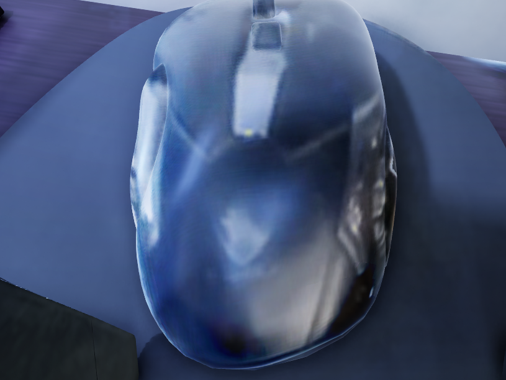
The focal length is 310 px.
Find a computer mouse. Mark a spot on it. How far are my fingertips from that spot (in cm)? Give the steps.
Where the fingertips would meet: pixel (320, 326), depth ≈ 7.2 cm
Computer mouse: pixel (233, 123), depth ≈ 6.2 cm
Forward = object depth - fingertip depth = 6.2 - 7.2 = -1.0 cm
Right of the fingertips ≈ -1.8 cm
Down from the fingertips ≈ -4.5 cm
Total distance = sqrt(forward^2 + right^2 + down^2) = sqrt((-1.0)^2 + (-1.8)^2 + (-4.5)^2) = 4.9 cm
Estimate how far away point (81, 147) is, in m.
0.102
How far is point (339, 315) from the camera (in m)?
0.069
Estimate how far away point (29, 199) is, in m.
0.093
